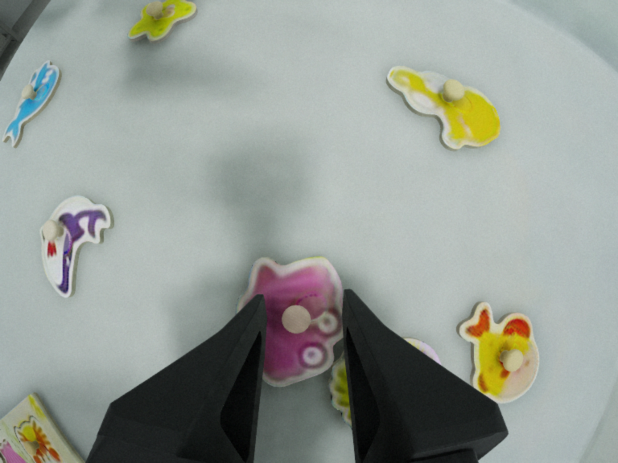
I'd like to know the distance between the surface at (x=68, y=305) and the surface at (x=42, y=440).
0.124m
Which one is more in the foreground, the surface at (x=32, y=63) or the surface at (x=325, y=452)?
the surface at (x=325, y=452)
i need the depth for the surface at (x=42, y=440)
0.116m
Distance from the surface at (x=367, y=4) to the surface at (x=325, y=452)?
0.262m
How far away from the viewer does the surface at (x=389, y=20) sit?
0.149m
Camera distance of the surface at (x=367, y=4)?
0.150m
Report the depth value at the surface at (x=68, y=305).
0.133m
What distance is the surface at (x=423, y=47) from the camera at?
0.147m
